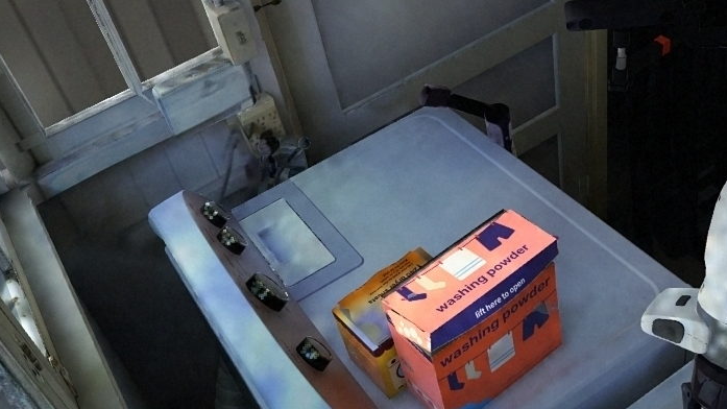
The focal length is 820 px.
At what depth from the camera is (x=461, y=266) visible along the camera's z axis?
1.086 meters

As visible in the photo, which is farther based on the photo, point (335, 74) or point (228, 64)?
point (335, 74)

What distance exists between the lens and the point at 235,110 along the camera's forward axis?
5.303 feet

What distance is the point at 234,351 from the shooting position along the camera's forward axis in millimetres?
1153

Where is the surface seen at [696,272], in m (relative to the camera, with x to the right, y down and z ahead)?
(0.987, 0.203, 2.411)

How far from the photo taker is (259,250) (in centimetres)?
151.8

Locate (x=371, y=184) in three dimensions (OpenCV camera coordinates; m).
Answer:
(0.016, -0.039, 1.593)

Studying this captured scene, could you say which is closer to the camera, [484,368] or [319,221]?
[484,368]

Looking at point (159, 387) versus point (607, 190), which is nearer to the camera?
point (159, 387)

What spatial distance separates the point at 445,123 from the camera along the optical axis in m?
1.680

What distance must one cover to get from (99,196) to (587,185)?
4.789 feet

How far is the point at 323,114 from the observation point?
181.7 cm

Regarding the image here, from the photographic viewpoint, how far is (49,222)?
5.223 ft

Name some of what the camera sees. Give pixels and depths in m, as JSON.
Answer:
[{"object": "orange box", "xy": [437, 333], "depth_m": 1.012}, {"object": "dryer timer dial", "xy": [273, 295], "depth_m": 1.242}]

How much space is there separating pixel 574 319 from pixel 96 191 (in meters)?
0.937

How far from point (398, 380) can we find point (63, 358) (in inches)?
19.00

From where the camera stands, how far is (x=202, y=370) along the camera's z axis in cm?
201.3

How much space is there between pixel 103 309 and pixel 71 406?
0.753 metres
